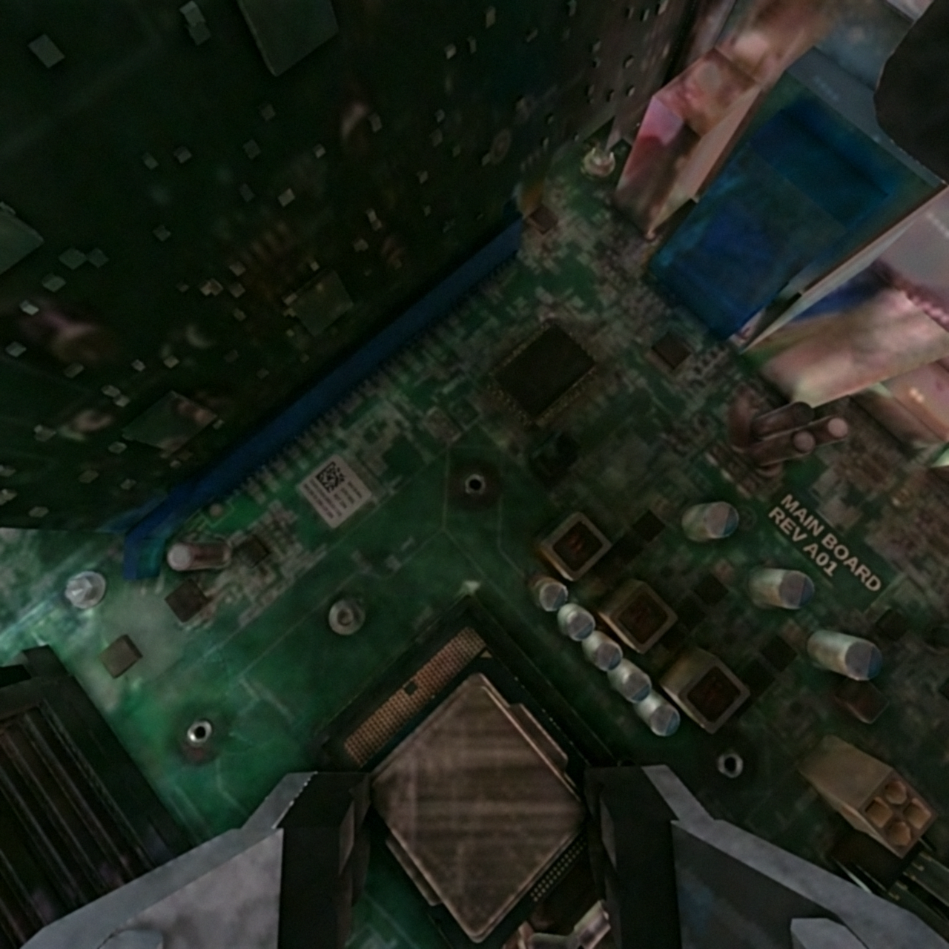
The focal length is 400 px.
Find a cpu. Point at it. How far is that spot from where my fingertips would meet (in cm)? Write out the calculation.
Where the fingertips would meet: at (477, 807), depth ≈ 7.5 cm
Cpu: at (448, 831), depth ≈ 7.1 cm
Forward = object depth - fingertip depth = 7.1 - 7.5 = -0.4 cm
Right of the fingertips ≈ -0.5 cm
Down from the fingertips ≈ 0.0 cm
Distance = sqrt(forward^2 + right^2 + down^2) = sqrt((-0.4)^2 + (-0.5)^2 + 0.0^2) = 0.6 cm
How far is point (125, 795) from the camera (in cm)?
7.6
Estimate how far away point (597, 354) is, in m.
0.095
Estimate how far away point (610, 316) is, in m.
0.096
